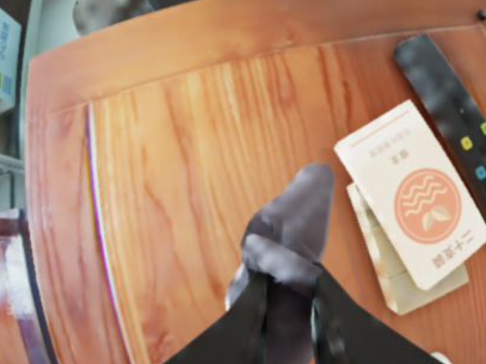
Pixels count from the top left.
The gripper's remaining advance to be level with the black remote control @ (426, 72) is 0.138 m.
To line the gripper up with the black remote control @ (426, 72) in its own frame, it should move 0.101 m right and 0.055 m up.
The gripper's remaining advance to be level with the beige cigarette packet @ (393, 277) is 0.054 m.
